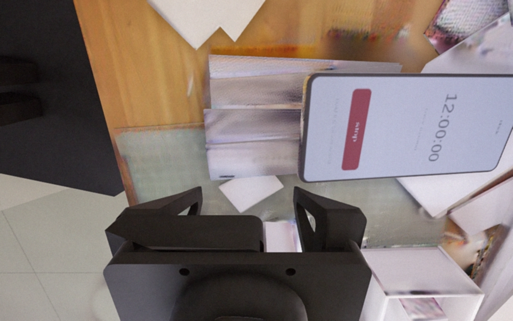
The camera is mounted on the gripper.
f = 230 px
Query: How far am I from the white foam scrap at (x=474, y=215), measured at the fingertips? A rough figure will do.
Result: Approx. 22 centimetres.
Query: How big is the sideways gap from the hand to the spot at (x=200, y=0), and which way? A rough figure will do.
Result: Left 3 centimetres.
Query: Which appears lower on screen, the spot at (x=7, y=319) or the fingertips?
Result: The spot at (x=7, y=319).
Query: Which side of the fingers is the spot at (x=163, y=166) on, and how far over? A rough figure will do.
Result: Left 7 centimetres.
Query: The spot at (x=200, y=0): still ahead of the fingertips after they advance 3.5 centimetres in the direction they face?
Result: No.
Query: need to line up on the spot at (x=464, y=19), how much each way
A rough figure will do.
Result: Right 15 centimetres, up 13 centimetres.
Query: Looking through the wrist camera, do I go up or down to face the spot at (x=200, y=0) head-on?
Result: Up.
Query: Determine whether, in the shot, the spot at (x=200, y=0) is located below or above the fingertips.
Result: Above.
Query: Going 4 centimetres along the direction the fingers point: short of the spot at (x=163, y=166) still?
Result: No.
